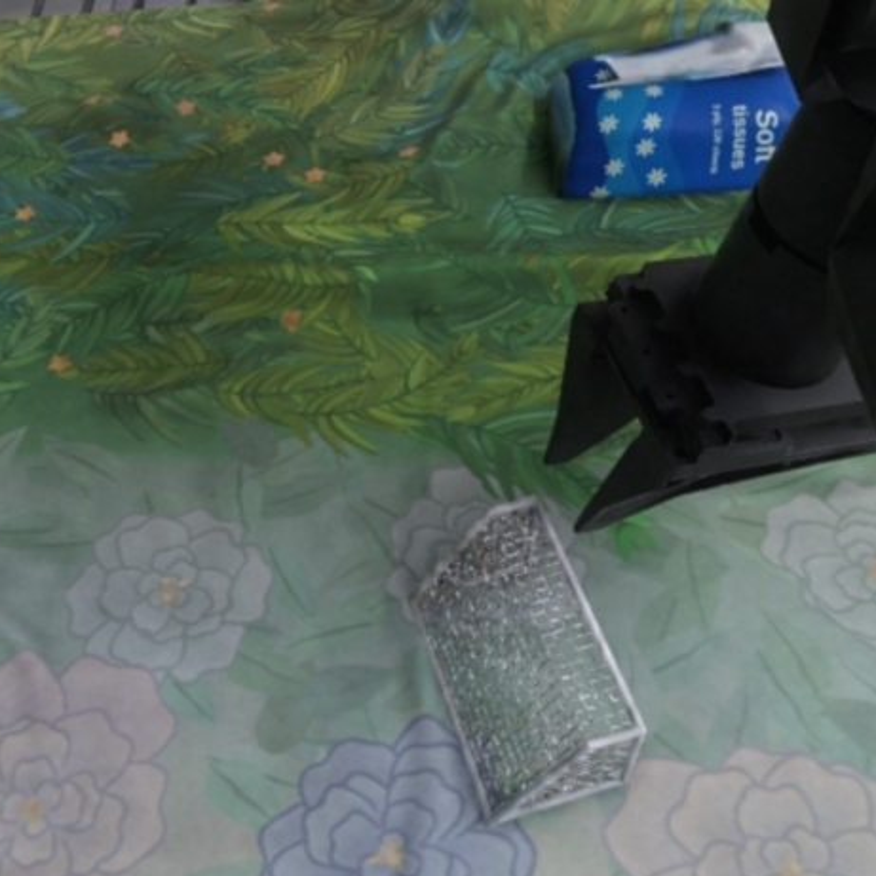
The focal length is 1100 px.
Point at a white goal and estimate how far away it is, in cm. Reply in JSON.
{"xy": [506, 814], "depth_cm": 44.9}
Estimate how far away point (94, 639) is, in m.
0.525
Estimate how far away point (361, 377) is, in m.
0.599
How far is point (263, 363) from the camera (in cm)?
60.6
